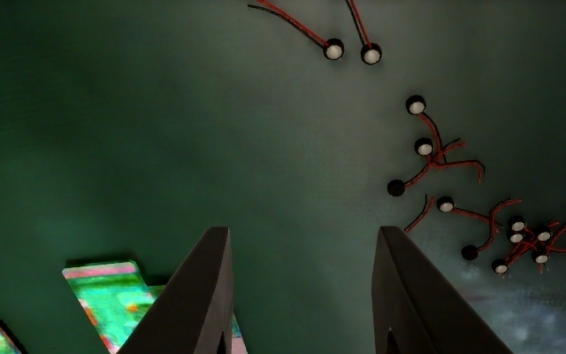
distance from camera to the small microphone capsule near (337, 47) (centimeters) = 11.3
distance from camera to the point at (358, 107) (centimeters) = 12.5
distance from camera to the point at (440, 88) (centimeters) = 12.2
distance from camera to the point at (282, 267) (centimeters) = 15.8
